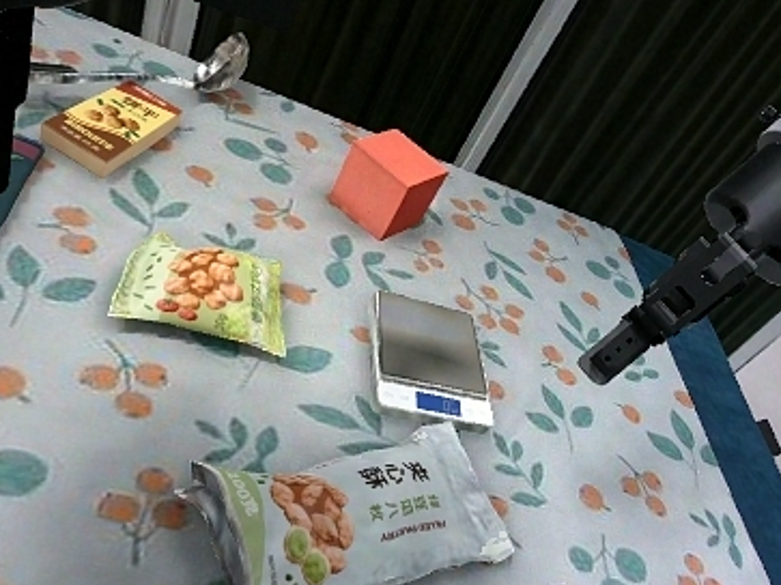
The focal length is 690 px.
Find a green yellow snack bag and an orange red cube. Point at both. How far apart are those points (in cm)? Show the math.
Green yellow snack bag: at (250, 306), depth ≈ 50.5 cm
Orange red cube: at (373, 175), depth ≈ 64.4 cm
Offset in the image plane ≈ 15.3 cm
Depth offset = 64.4 − 50.5 = 13.9 cm
Distance = √(offset in the image plane² + depth offset²) = √(15.3² + 13.9²) = 20.7 cm
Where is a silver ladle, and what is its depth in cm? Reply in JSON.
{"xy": [214, 78], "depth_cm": 66.6}
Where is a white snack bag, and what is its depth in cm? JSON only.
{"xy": [394, 500], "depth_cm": 44.2}
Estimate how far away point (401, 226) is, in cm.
69.1
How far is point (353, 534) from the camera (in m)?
0.410
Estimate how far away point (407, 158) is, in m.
0.663
